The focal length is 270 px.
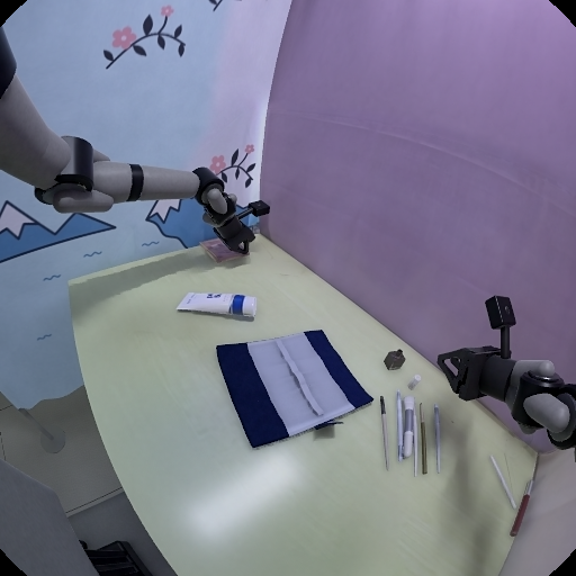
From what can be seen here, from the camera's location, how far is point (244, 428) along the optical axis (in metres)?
0.342

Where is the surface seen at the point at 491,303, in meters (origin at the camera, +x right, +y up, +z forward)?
(0.269, -0.020, 0.284)

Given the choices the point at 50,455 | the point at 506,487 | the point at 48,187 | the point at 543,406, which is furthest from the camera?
the point at 50,455

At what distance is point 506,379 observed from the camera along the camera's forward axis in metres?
0.235

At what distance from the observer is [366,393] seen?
1.406 ft

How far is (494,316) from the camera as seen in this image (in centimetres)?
27.6

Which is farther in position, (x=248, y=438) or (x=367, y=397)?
(x=367, y=397)

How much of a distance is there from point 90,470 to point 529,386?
1.300 meters

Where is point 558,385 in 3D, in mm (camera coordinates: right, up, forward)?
(270, -97, 156)

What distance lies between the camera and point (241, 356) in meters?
0.443

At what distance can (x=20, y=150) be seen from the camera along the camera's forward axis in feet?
0.442

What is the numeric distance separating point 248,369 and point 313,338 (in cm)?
15.3

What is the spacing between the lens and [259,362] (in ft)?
1.472

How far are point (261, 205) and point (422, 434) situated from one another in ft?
1.978

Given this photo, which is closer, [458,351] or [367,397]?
[458,351]

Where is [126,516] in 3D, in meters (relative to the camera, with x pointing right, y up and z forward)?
(-0.485, -0.688, 0.488)

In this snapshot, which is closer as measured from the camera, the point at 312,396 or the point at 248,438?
the point at 248,438

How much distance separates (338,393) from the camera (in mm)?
422

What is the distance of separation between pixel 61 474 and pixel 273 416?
3.525ft

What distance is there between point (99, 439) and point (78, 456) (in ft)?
0.435

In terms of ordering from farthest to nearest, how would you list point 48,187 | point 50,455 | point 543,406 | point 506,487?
point 50,455 → point 506,487 → point 48,187 → point 543,406

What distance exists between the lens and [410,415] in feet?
1.281

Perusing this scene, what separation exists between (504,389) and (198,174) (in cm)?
59.8
